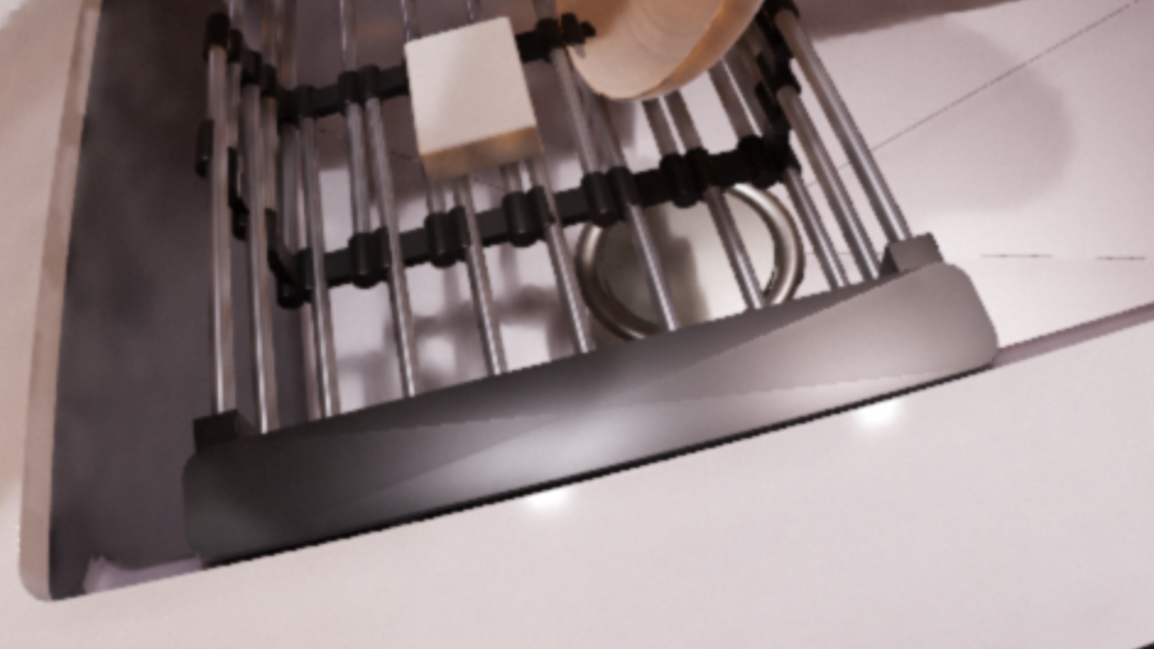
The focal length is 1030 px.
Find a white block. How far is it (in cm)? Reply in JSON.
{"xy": [483, 131], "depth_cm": 38.3}
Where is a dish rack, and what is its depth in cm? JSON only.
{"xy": [942, 314], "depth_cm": 24.8}
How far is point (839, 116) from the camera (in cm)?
29.5
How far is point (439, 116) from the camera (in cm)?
39.2
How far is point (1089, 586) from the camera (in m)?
0.178
